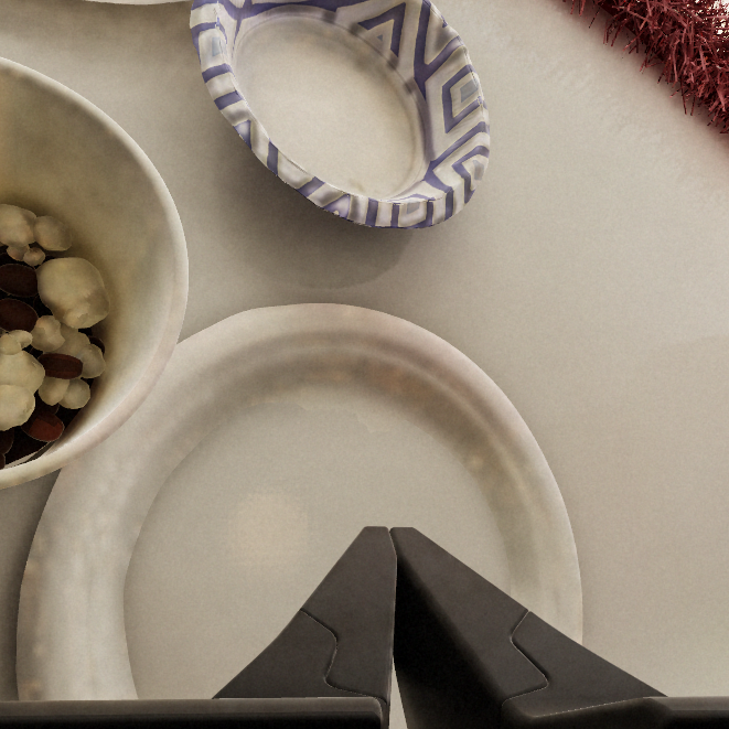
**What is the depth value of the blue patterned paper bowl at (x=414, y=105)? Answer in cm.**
around 33.8cm

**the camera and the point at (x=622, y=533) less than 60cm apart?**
yes

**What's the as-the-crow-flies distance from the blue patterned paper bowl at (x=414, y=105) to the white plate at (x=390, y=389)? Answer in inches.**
around 6.3in

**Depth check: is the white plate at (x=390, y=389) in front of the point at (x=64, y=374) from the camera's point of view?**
no

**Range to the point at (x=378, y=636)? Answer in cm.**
around 6.7cm

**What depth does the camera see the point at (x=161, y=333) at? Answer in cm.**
around 13.4cm

